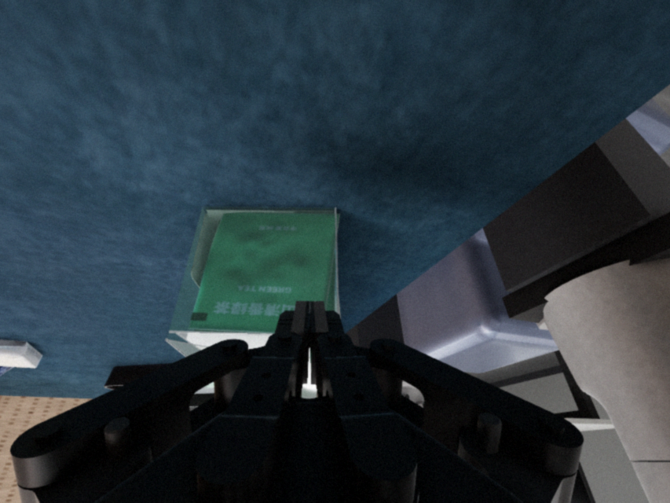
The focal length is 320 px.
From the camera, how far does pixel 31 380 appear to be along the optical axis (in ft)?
2.107

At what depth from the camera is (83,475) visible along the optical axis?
2.57 inches

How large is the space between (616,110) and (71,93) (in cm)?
28.1

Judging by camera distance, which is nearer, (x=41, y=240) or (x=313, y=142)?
(x=313, y=142)

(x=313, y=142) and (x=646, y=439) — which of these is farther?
(x=646, y=439)

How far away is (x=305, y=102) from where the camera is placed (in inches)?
6.39

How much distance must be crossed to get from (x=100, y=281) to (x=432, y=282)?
0.464 metres

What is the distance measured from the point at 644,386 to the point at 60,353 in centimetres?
72.6

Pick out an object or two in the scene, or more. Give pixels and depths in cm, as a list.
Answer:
- small white tissue pack [23,357]: 44.2 cm

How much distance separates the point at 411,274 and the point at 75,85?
11.15 inches

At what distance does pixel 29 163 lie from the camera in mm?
185

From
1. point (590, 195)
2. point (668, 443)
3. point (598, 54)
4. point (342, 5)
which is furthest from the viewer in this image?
point (590, 195)

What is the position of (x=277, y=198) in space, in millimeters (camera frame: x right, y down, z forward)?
(-40, -37, 220)

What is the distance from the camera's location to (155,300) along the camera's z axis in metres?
0.348

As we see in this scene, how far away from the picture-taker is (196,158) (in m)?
0.188

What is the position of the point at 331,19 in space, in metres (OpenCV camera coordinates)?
(-0.002, -0.097, 0.132)

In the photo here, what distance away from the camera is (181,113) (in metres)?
0.164

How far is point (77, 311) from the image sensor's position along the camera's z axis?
14.40 inches
